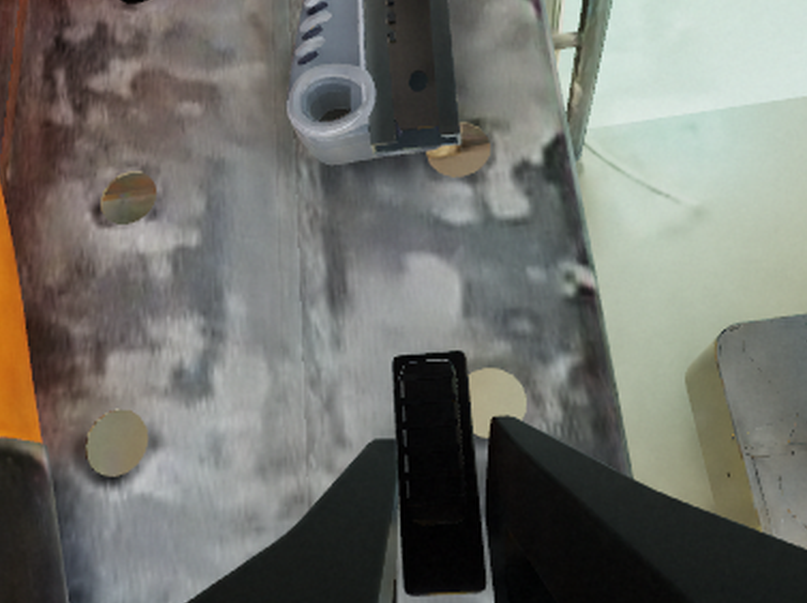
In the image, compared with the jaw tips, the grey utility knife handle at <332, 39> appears higher.
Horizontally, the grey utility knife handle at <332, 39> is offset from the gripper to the left.
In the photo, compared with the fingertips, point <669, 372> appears higher.
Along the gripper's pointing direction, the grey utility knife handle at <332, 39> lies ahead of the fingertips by 8cm.
